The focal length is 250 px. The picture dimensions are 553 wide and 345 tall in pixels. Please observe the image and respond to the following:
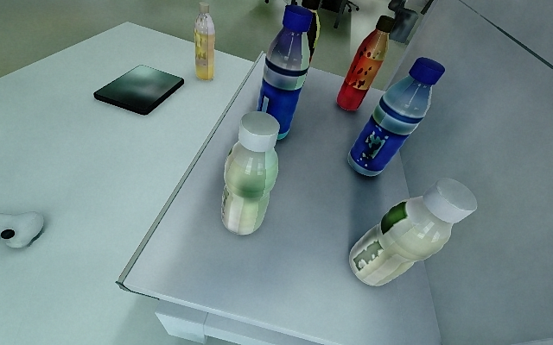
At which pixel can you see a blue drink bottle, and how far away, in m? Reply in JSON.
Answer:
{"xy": [400, 109], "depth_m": 0.373}

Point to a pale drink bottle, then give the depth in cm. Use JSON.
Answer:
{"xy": [415, 227], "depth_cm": 24.7}

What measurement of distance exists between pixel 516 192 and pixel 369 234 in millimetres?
161

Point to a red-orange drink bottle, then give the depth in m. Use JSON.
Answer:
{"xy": [353, 84], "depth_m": 0.579}

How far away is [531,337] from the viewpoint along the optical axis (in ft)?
0.728

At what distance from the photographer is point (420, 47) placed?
1.975 feet

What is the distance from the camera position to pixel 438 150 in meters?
0.425

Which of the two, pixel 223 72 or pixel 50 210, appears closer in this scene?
pixel 50 210

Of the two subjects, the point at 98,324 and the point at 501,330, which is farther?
the point at 98,324

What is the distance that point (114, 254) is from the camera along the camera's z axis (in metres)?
0.454

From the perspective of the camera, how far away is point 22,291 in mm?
392

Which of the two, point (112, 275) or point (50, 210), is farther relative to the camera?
point (50, 210)

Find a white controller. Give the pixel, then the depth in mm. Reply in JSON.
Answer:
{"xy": [24, 224], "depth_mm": 419}

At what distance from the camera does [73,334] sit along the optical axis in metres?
0.371

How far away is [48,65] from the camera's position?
0.777 m

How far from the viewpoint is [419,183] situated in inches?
17.80

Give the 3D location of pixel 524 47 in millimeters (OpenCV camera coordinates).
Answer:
(312, -159, 314)

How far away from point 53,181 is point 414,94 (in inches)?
27.70

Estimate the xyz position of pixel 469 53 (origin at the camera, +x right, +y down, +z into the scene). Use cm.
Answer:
(32.3, -20.0, 41.5)

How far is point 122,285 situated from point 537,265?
16.77 inches

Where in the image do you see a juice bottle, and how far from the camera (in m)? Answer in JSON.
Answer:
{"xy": [206, 33], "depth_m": 0.778}

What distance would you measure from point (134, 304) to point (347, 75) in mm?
626
